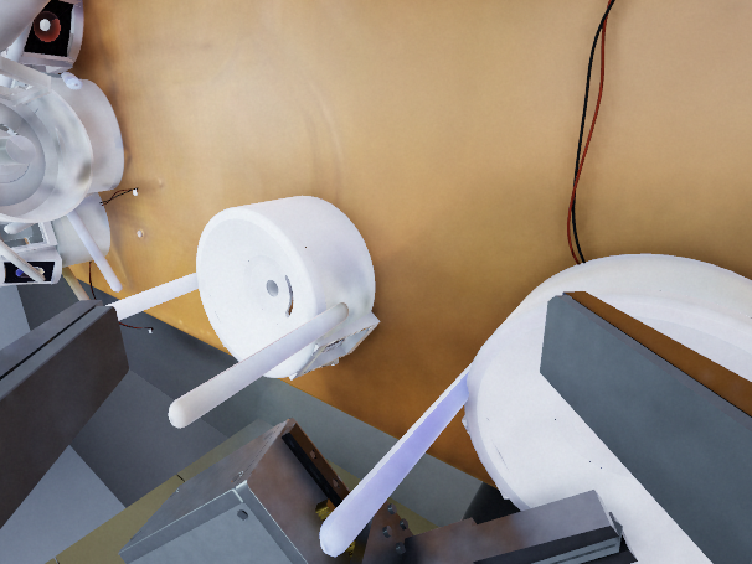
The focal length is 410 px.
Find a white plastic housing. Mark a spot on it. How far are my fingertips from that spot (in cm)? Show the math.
Where the fingertips would meet: pixel (330, 334), depth ~ 7.7 cm
White plastic housing: pixel (309, 252), depth ~ 19.3 cm
Ahead = object depth - fingertip depth = 19.3 - 7.7 = 11.6 cm
Right of the fingertips ~ -0.7 cm
Down from the fingertips ~ -2.8 cm
Straight-line distance = sqrt(ahead**2 + right**2 + down**2) = sqrt(11.6**2 + (-0.7)**2 + (-2.8)**2) = 12.0 cm
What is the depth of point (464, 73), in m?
0.17
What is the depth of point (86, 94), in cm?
33.7
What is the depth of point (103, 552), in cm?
116.6
